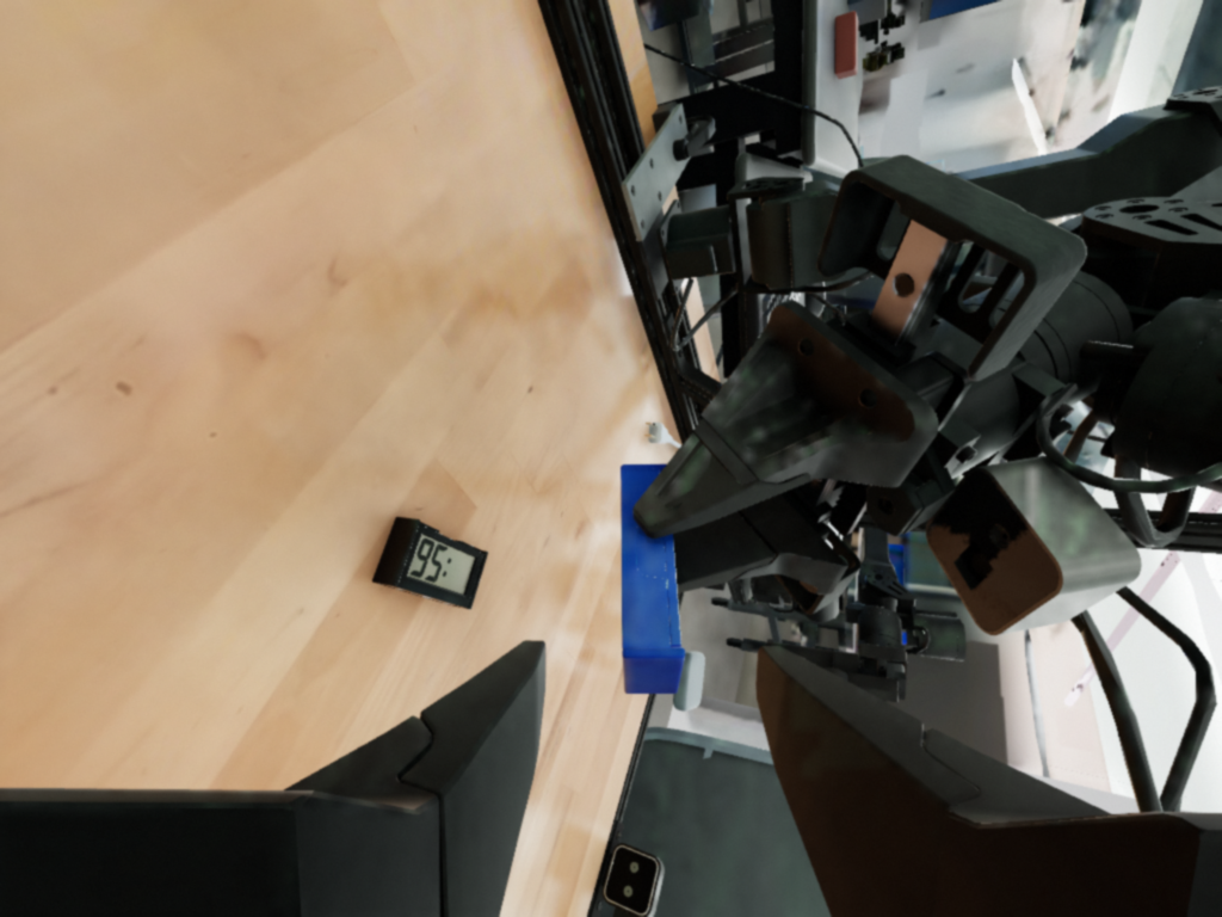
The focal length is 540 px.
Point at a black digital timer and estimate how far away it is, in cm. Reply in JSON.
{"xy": [408, 547], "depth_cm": 26.0}
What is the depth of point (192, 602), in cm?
19.3
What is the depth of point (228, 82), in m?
0.20
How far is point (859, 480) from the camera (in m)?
0.15
